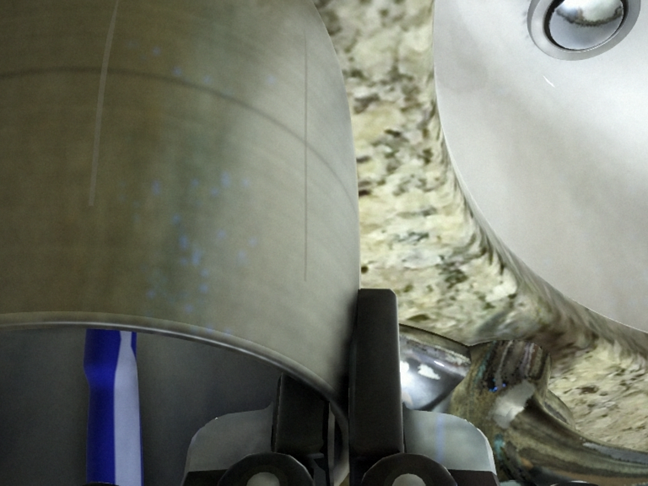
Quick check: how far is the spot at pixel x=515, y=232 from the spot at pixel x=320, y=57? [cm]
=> 23.9 cm
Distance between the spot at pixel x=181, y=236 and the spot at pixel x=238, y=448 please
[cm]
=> 3.0 cm
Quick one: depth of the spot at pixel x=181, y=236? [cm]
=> 10.6 cm
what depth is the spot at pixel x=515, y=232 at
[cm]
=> 37.1 cm
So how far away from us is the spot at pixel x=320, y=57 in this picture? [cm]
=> 15.0 cm
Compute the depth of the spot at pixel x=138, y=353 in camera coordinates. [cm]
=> 18.4 cm
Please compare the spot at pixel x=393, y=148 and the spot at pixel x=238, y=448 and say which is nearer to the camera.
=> The spot at pixel x=238, y=448
